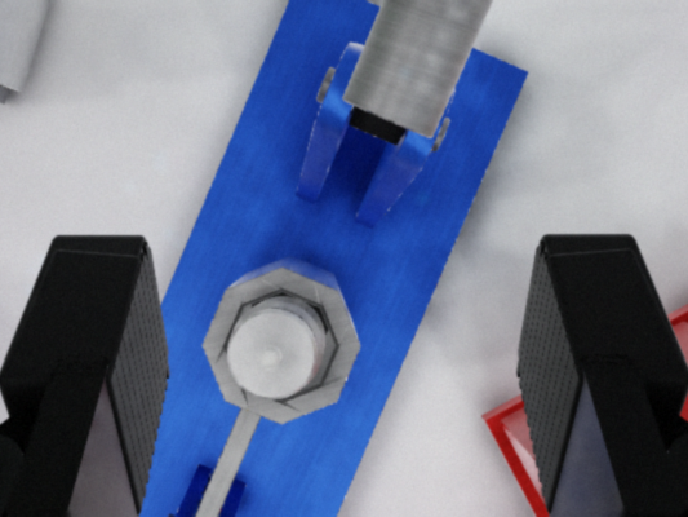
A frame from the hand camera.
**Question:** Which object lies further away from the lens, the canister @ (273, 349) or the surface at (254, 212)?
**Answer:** That's the surface at (254, 212).

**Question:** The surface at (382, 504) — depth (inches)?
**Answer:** 11.5 in from the camera.

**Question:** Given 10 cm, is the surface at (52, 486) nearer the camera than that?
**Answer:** yes

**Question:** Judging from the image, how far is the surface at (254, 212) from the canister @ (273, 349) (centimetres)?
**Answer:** Roughly 9.3 cm.

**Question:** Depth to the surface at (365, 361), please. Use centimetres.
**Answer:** 27.7 cm or so.

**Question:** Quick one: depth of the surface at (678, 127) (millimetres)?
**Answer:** That's 288 mm.

